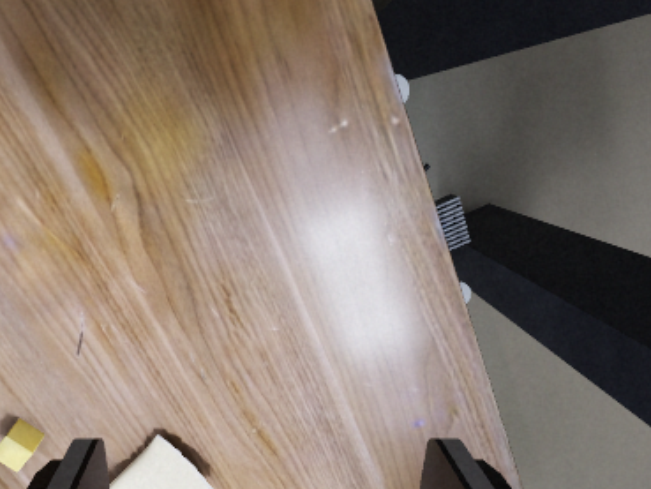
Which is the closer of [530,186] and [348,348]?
[348,348]

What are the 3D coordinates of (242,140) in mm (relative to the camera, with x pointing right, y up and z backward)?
(-57, 67, -315)

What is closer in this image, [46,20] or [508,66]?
[46,20]

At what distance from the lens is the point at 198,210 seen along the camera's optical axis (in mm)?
321

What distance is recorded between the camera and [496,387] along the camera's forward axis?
4.675 feet

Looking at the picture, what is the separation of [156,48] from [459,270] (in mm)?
1036

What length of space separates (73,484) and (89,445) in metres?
0.013

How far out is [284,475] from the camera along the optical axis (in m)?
0.384

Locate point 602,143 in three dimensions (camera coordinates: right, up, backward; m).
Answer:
(0.636, 0.223, -1.293)

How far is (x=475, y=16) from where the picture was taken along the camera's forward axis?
0.695 m

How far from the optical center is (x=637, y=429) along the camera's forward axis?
1.529 m

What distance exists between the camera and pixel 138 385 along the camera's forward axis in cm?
34.4

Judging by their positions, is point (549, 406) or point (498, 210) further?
point (549, 406)

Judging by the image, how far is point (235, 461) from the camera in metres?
0.374

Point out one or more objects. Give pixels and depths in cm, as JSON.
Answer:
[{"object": "yellow block", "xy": [14, 443], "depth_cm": 31.3}]

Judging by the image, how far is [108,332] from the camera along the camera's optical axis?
330 millimetres

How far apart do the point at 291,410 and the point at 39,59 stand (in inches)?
12.04

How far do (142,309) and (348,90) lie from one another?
207 mm
